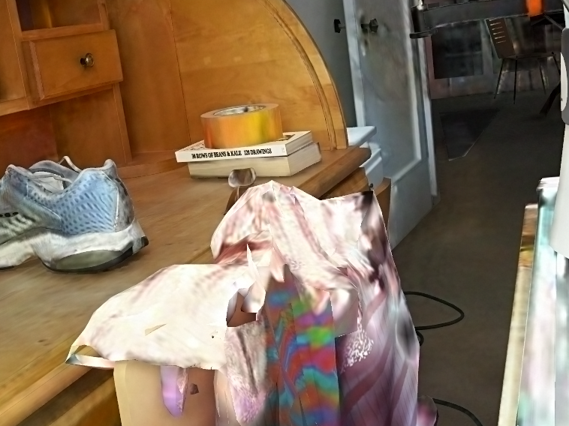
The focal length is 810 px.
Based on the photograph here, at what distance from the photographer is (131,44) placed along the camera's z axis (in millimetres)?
1379

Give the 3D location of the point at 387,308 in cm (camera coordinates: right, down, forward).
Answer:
(7.4, 6.9, 58.9)

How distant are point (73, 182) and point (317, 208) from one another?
292mm

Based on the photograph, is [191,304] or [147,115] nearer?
[191,304]

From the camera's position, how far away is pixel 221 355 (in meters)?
0.483

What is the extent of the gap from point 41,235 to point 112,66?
513 mm

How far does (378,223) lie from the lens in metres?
0.618

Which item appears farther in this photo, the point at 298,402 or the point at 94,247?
the point at 94,247

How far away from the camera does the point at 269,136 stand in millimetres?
1159

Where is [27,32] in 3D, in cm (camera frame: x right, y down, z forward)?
(-35.5, -24.9, 109.7)

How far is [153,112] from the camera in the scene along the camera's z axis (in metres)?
1.400

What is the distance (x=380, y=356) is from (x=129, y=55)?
965mm

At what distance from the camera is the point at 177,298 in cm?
50.7

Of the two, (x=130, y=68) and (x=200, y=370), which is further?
(x=130, y=68)

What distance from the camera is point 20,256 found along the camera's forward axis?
32.68 inches

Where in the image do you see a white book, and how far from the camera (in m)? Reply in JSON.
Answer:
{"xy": [296, 141], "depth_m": 1.159}

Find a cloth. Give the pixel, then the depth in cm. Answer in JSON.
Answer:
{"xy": [277, 391], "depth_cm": 51.4}

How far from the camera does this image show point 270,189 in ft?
1.962

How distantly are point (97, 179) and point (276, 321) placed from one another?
0.317 meters

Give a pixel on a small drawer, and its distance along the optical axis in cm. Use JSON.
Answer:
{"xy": [47, 73], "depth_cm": 110.6}

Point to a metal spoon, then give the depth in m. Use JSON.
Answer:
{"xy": [239, 175], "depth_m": 1.126}

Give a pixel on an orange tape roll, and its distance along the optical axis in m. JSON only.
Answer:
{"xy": [266, 118], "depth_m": 1.154}
